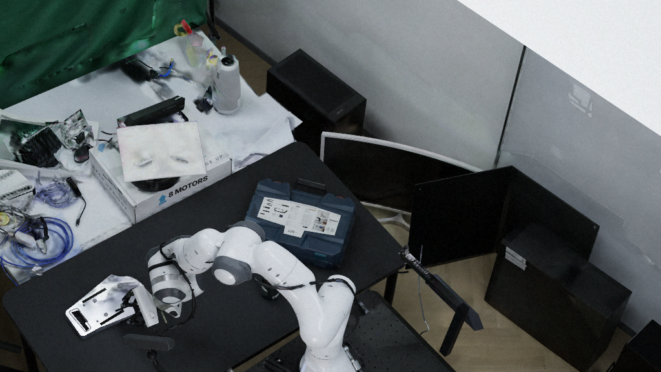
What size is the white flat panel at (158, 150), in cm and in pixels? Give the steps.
True size ≈ 30.1 cm
Edges: (120, 155), (202, 146)
Apparent size = sqrt((202 - 120)^2 + (155 - 146)^2) = 82 px
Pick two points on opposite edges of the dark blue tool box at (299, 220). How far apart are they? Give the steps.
True size ≈ 38.0 cm
Edges: (248, 207), (350, 233)
Apparent size = sqrt((350 - 248)^2 + (233 - 207)^2) = 105 px
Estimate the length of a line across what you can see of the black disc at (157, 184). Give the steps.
True size ≈ 14.2 cm
Edges: (137, 187), (176, 183)
Apparent size = sqrt((176 - 137)^2 + (187 - 183)^2) = 39 px
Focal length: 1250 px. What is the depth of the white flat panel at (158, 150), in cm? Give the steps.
Depth = focal length * true size / apparent size = 1250 * 30.1 / 82 = 458.8 cm
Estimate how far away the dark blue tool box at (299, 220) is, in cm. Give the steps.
Depth = focal length * true size / apparent size = 1250 * 38.0 / 105 = 452.4 cm
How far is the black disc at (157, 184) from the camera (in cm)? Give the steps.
Depth = focal length * true size / apparent size = 1250 * 14.2 / 39 = 455.1 cm
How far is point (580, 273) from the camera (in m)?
4.916
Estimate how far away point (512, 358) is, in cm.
514.8
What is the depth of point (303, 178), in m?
4.725
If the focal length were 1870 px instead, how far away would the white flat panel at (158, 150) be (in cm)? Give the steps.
Depth = focal length * true size / apparent size = 1870 * 30.1 / 82 = 686.4 cm
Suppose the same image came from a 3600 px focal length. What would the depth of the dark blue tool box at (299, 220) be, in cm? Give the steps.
Depth = focal length * true size / apparent size = 3600 * 38.0 / 105 = 1302.9 cm
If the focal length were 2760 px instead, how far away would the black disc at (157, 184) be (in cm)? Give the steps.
Depth = focal length * true size / apparent size = 2760 * 14.2 / 39 = 1004.9 cm
